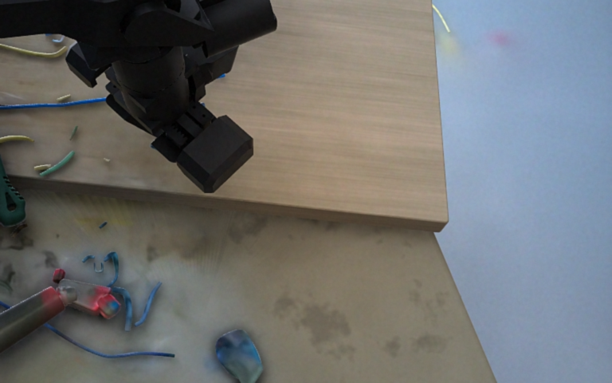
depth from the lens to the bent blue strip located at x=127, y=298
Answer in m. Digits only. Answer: 0.733
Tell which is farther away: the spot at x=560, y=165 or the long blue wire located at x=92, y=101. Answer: spot at x=560, y=165
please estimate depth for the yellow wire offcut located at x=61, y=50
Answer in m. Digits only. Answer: 0.813
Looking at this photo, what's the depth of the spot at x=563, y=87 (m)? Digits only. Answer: 1.528
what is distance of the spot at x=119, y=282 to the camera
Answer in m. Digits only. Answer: 0.745
